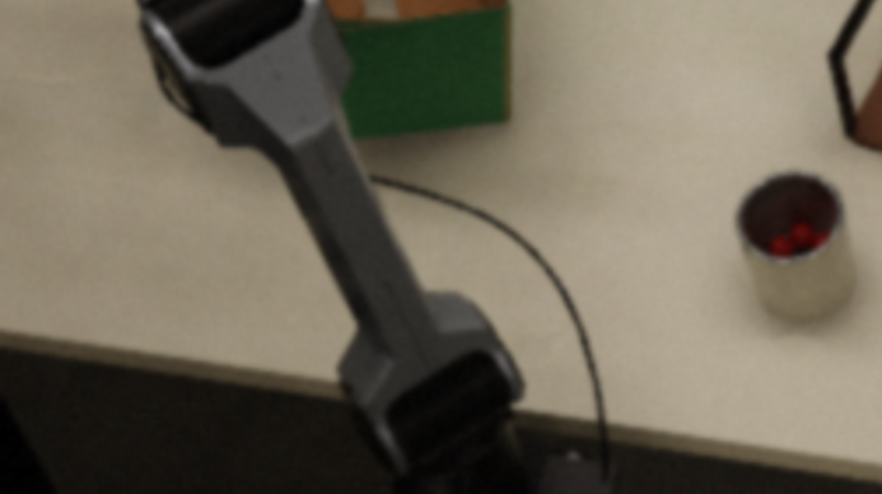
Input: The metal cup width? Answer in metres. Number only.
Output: 0.07
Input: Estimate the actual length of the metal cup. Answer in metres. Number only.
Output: 0.10
